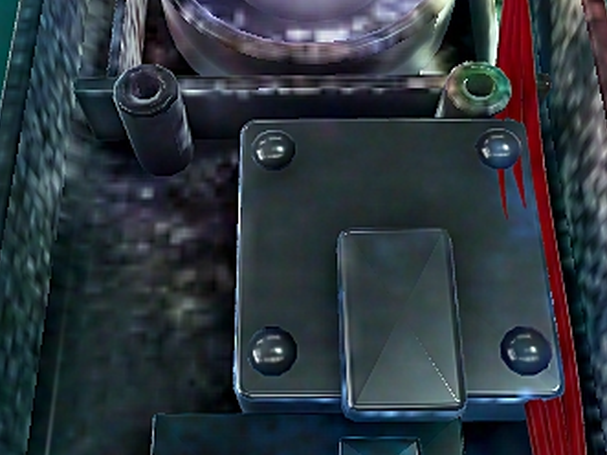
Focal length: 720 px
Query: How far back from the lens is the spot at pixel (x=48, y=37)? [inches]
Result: 3.6 in
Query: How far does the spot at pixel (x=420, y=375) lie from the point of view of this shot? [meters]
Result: 0.069 m
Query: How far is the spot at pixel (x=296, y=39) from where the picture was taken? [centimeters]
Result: 9.8 cm
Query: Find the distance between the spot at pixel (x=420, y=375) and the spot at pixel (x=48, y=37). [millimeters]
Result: 62 mm
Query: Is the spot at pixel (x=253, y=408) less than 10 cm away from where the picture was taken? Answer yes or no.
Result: Yes
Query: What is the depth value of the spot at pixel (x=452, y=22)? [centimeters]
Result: 10.9 cm
